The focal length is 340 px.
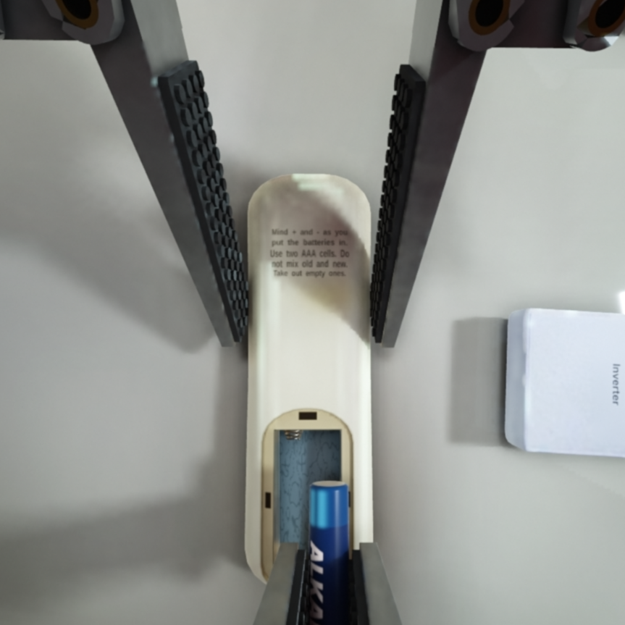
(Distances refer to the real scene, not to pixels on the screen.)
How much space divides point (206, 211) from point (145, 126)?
20 mm

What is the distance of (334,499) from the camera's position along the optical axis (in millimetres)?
82

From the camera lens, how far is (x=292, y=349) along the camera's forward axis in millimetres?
113

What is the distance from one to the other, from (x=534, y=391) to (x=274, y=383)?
0.087 m

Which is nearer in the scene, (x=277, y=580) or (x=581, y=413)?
(x=277, y=580)

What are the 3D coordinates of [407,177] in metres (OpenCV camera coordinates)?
(0.021, -0.030, 0.074)

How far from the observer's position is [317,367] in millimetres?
111

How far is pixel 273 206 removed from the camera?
0.117 m

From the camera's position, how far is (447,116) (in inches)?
2.57

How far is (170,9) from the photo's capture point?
0.071 meters

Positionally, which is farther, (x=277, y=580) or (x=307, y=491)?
(x=307, y=491)

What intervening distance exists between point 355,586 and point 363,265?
0.294 feet

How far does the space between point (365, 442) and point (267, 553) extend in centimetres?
4.7

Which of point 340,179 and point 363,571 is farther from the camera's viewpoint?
point 340,179

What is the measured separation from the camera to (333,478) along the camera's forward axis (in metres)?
0.119

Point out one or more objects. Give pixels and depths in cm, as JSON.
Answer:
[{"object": "large white remote", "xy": [565, 371], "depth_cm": 10.8}]

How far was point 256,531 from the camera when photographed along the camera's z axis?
107mm

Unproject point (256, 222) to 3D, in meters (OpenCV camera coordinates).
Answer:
(-0.019, -0.031, 0.119)
